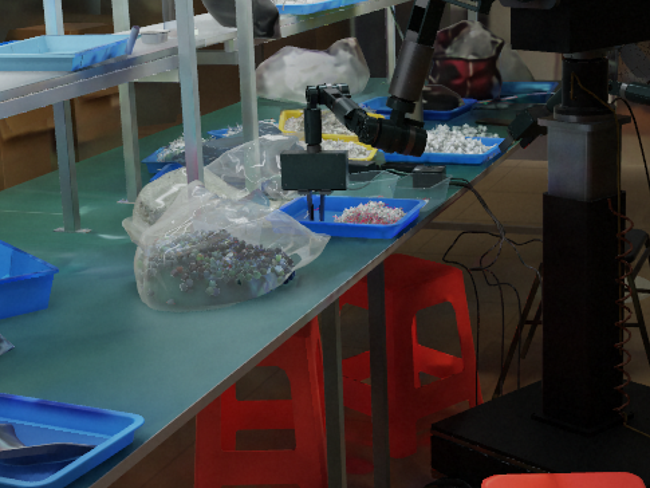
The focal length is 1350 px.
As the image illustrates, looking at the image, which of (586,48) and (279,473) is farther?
(279,473)

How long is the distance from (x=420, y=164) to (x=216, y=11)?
73.4cm

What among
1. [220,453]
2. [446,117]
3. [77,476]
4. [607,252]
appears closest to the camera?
[77,476]

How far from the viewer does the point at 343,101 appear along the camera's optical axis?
9.442 feet

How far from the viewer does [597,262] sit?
297.0cm

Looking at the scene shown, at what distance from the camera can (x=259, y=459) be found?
3.267 metres

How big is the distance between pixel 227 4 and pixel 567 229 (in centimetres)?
99.1

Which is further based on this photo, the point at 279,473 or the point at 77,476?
the point at 279,473

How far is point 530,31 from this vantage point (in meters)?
2.838

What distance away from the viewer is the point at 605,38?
284.0cm

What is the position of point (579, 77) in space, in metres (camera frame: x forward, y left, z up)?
(2.902, -0.549, 0.360)

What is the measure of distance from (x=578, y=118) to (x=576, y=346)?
515 millimetres

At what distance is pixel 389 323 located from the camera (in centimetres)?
358.7

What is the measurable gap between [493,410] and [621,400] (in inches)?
11.83

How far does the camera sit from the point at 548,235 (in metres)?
3.024

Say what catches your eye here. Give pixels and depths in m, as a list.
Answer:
- shelf post (184, 24): 2.920 m
- light blue container (60, 58): 2.563 m
- clear box (413, 184): 3.359 m

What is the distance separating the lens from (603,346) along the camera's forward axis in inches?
119.68

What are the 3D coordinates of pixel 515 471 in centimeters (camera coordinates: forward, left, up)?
(296.1, -41.8, -49.9)
